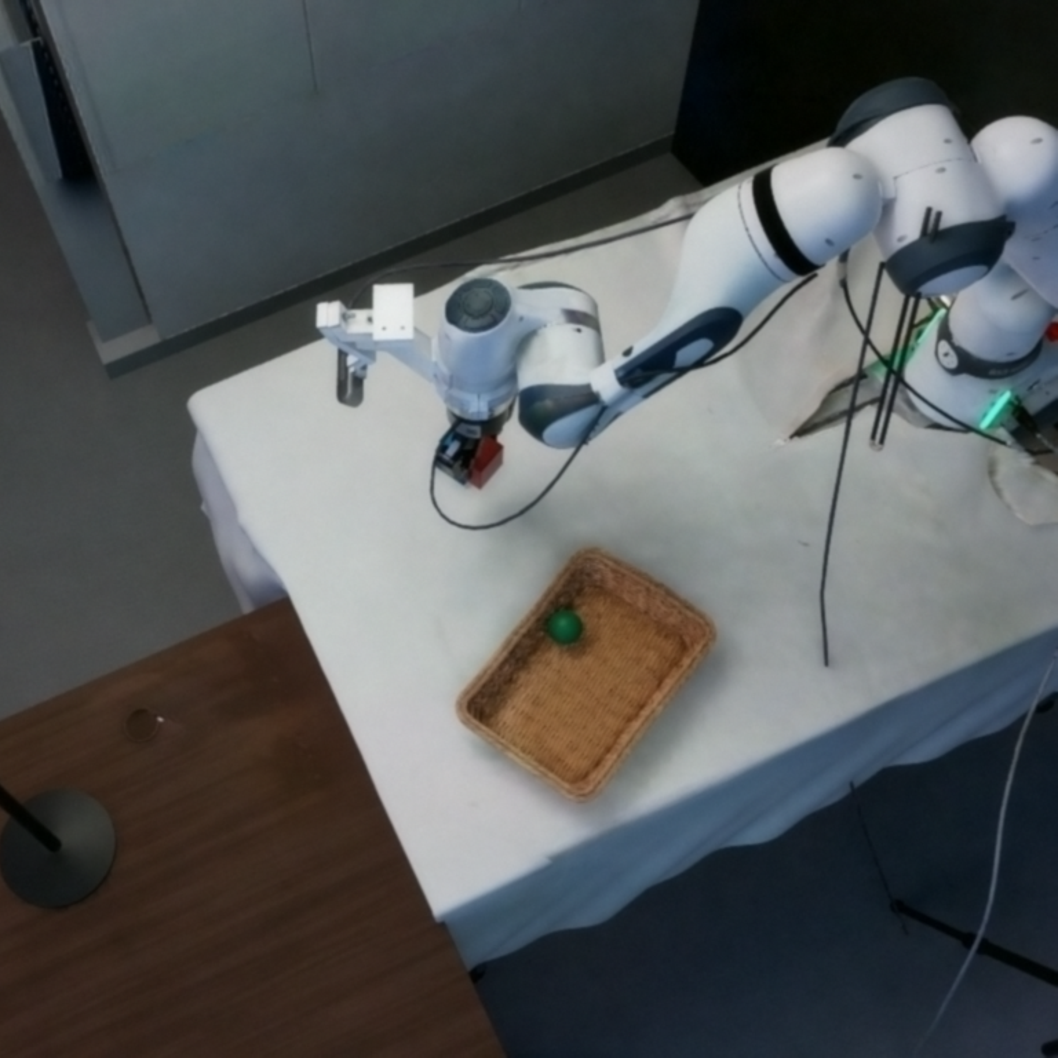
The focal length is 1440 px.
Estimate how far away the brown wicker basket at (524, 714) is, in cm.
185.9
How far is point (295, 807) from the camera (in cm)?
181.5
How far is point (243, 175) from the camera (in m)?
2.616
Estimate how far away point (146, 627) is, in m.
2.720
